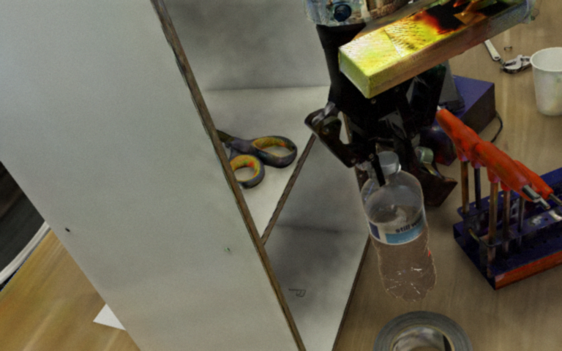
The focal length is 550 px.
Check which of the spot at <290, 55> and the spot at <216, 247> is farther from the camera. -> The spot at <290, 55>.
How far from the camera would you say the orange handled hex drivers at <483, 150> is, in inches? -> 27.2in.
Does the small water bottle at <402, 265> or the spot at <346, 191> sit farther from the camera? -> The spot at <346, 191>.
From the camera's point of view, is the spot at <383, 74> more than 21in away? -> No.
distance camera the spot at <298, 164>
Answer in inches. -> 25.7in.
